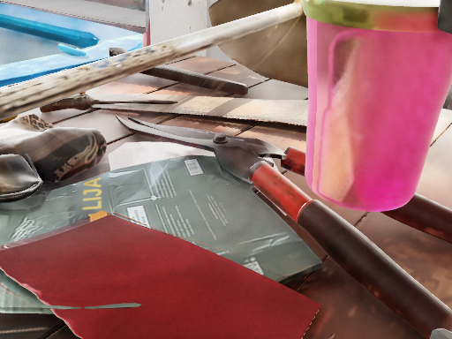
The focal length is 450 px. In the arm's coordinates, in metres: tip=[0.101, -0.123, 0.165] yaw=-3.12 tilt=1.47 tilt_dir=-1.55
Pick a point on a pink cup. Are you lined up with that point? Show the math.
Pink cup: pixel (393, 77)
Spot straight below the gripper: below the image
Gap right in the image ≈ 0.098 m
Gap up in the image ≈ 0.174 m
Image right, in the arm's axes = (cos(yaw), sin(yaw)) = (cos(-3.12), sin(-3.12)) = (-1.000, -0.022)
Image up, in the arm's axes = (-sin(yaw), cos(yaw)) = (0.022, -1.000)
Move = gap right * image right + gap up * image up = 0.098 * (-1.000, -0.022) + 0.174 * (0.022, -1.000) = (-0.094, -0.176) m
Goal = tip + move = (0.101, -0.123) + (-0.094, -0.176) = (0.007, -0.299) m
Distance to move = sqrt((-0.094)^2 + (-0.176)^2) = 0.200 m
Lined up (within 0.02 m)? 0.200 >= 0.02, so no
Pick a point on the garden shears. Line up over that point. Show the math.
Garden shears: pixel (332, 235)
Spot straight below the gripper: below the image
Gap right in the image ≈ 0.093 m
Gap up in the image ≈ 0.222 m
Image right, in the arm's axes = (cos(yaw), sin(yaw)) = (cos(-3.12), sin(-3.12)) = (-1.000, -0.022)
Image up, in the arm's axes = (-sin(yaw), cos(yaw)) = (0.022, -1.000)
Move = gap right * image right + gap up * image up = 0.093 * (-1.000, -0.022) + 0.222 * (0.022, -1.000) = (-0.088, -0.224) m
Goal = tip + move = (0.101, -0.123) + (-0.088, -0.224) = (0.013, -0.347) m
Distance to move = sqrt((-0.088)^2 + (-0.224)^2) = 0.241 m
Lined up already (within 0.02 m)? 0.241 >= 0.02, so no
